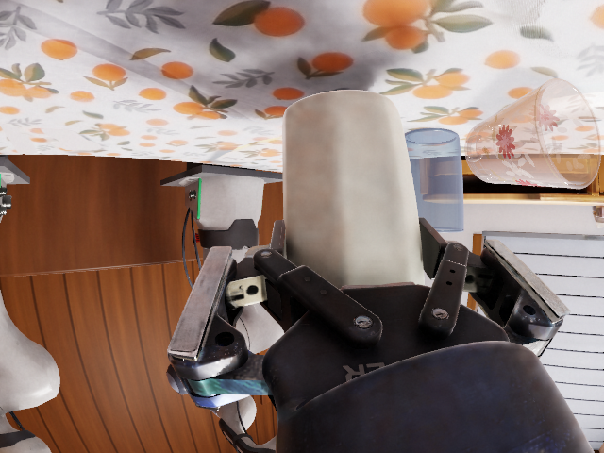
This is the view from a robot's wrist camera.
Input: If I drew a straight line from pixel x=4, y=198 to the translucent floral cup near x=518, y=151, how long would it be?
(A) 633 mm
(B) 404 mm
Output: A
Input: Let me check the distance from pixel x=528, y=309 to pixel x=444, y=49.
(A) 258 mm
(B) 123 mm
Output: B
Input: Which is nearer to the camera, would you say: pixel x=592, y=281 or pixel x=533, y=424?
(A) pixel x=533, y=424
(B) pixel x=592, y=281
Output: A
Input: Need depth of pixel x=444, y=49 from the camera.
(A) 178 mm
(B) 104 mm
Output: B
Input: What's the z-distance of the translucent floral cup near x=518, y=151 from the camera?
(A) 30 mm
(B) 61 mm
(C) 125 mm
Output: C
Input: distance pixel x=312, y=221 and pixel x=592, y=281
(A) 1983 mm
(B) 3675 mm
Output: A
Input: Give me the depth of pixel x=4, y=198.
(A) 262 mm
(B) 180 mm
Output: A
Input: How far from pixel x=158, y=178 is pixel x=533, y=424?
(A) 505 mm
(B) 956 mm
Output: B
